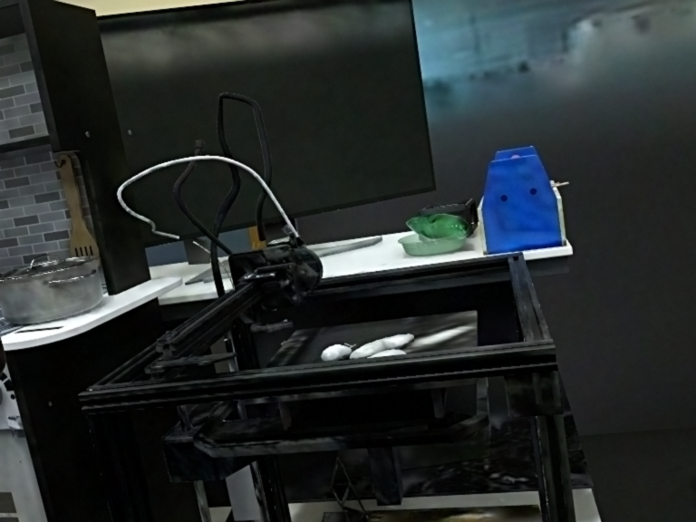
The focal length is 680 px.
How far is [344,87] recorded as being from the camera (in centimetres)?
122.1

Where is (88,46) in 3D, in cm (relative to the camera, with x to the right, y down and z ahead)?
(-33.7, -27.8, 88.7)

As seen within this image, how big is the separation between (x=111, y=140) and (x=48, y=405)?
359 mm

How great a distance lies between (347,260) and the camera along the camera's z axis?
110.9cm

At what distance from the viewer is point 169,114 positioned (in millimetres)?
1138

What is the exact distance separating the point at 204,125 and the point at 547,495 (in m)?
0.838

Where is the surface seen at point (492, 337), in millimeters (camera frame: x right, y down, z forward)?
(250, 132, 1180)

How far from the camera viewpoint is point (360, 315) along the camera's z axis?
119.2cm

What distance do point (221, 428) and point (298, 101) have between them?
0.658m

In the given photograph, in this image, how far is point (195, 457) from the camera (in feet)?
2.383

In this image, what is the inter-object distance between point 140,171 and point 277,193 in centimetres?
23.6

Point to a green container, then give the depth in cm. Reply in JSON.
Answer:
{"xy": [445, 236], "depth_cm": 101.7}

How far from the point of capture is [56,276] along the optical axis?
0.764 meters

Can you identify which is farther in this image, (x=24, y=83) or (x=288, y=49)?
(x=288, y=49)

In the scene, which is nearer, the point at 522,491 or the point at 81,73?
the point at 81,73

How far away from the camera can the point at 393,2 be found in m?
1.224

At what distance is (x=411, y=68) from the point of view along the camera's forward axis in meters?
1.253

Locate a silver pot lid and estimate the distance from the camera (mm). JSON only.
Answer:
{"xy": [47, 267], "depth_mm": 787}

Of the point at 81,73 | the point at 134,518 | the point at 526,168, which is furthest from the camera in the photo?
the point at 526,168

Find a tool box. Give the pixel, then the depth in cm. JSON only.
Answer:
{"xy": [528, 221], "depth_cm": 93.6}
